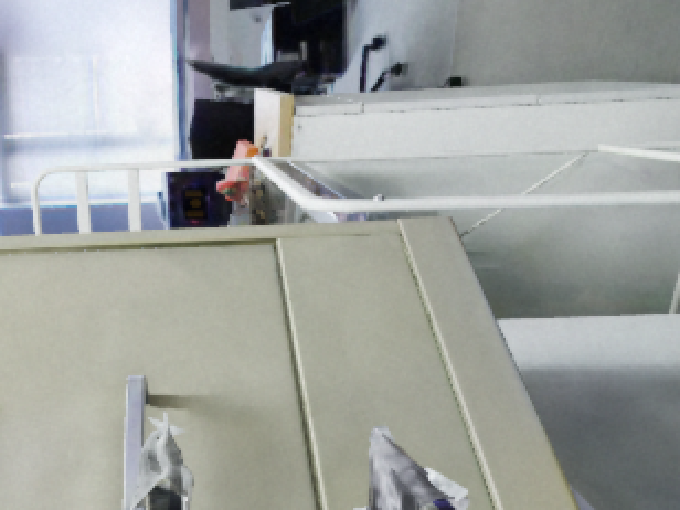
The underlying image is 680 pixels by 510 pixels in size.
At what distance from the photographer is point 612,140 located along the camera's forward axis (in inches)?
57.74

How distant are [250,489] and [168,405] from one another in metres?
0.069

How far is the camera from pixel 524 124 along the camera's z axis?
1416mm

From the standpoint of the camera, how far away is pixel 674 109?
4.848 feet

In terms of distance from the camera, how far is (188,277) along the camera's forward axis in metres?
0.432

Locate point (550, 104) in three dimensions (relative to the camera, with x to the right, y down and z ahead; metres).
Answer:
(0.355, -0.261, 1.417)

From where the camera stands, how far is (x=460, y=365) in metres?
0.407

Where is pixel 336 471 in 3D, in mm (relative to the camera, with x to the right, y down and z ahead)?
(-3, 115, 341)

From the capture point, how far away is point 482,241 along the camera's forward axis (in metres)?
1.464

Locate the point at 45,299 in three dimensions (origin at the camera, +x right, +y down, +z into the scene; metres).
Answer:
(-0.195, 0.028, 0.396)

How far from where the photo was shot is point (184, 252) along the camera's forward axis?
448 millimetres

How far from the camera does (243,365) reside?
385mm

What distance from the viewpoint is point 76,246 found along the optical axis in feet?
1.416

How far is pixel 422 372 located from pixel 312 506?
110 millimetres

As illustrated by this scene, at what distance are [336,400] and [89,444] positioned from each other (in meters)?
0.142
